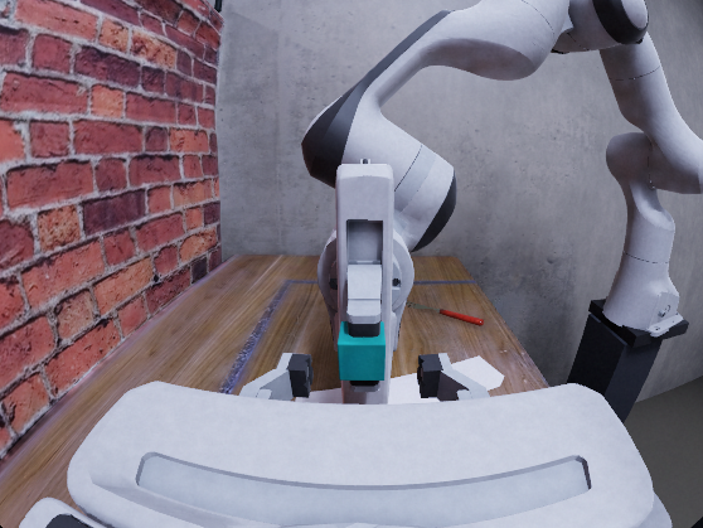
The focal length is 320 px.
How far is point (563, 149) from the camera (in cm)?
92.3
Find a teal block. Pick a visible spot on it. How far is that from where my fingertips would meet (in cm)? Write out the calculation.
Where the fingertips would meet: at (364, 364), depth ≈ 16.2 cm
Teal block: at (354, 359), depth ≈ 16.1 cm
Ahead = object depth − fingertip depth = 16.1 − 16.2 = -0.1 cm
Right of the fingertips ≈ -0.5 cm
Down from the fingertips ≈ -0.3 cm
Distance = √(ahead² + right² + down²) = √((-0.1)² + (-0.5)² + (-0.3)²) = 0.6 cm
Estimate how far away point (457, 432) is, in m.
0.09
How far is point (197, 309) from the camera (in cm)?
63.3
